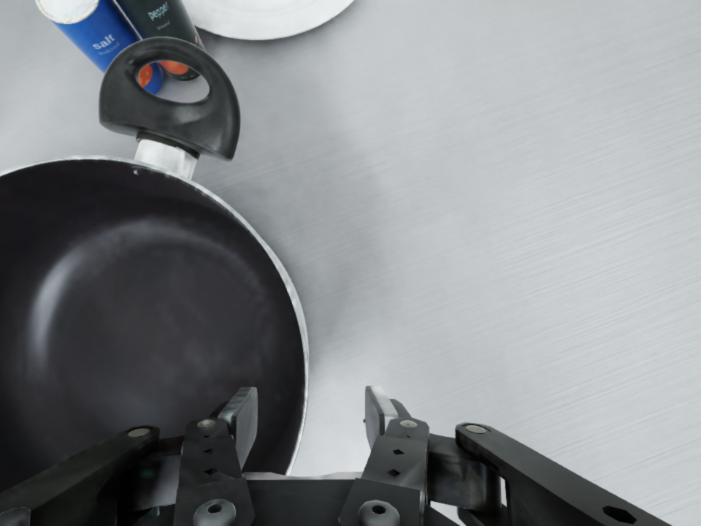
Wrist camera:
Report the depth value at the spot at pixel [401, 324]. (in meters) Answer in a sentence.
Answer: The spot at pixel [401, 324] has a depth from the camera of 0.292m.
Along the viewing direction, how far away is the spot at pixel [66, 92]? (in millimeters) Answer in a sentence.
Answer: In camera coordinates, the spot at pixel [66, 92] has a depth of 273mm.
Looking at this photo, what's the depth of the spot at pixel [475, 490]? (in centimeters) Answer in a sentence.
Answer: The spot at pixel [475, 490] has a depth from the camera of 9.6cm.
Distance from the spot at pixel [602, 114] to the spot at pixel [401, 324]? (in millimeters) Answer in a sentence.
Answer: Measured point to point, the spot at pixel [401, 324] and the spot at pixel [602, 114] are 258mm apart.
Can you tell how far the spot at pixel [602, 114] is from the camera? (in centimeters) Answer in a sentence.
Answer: From where the picture was taken, the spot at pixel [602, 114] is about 32.4cm away.
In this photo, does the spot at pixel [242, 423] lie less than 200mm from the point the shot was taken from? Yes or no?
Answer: yes
